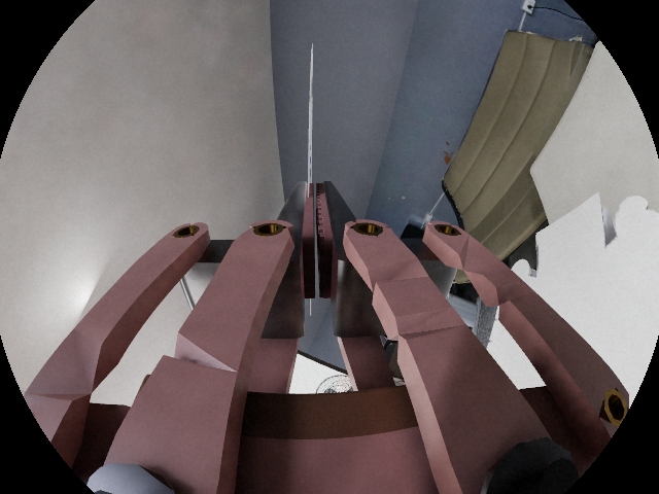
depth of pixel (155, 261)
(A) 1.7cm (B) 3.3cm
B
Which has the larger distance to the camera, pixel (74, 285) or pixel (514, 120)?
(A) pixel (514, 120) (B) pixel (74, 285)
A
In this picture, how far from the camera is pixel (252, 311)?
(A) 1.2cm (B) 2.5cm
B
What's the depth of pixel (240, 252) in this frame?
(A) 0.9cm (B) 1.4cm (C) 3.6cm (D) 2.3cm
C
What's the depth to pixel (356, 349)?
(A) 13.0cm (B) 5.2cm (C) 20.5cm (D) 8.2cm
B
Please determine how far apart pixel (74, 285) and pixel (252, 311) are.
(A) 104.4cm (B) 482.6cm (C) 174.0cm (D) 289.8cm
C
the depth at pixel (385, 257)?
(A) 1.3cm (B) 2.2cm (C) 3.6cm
C
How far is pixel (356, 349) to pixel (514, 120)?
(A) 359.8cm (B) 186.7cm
B
